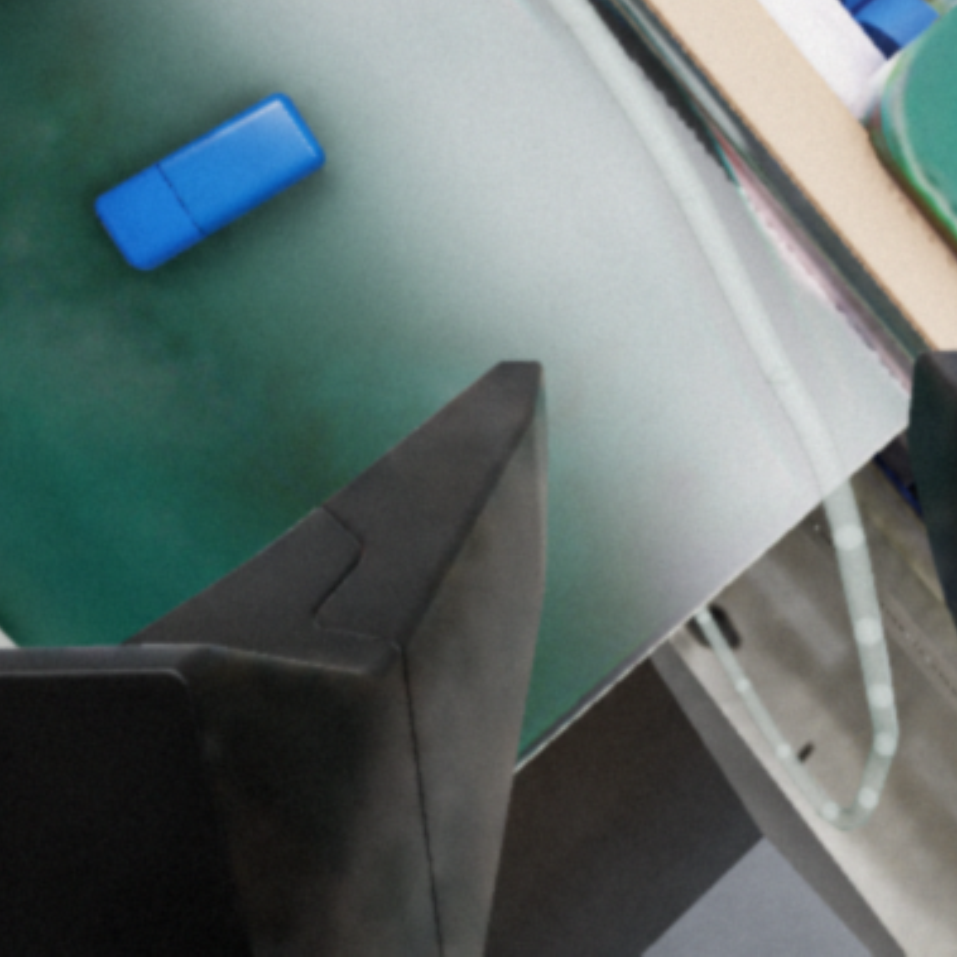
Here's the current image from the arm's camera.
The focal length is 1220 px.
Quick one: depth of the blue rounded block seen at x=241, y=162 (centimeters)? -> 32.4
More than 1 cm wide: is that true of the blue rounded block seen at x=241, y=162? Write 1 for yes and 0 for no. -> 1
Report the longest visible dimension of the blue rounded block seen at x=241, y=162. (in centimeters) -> 3.9
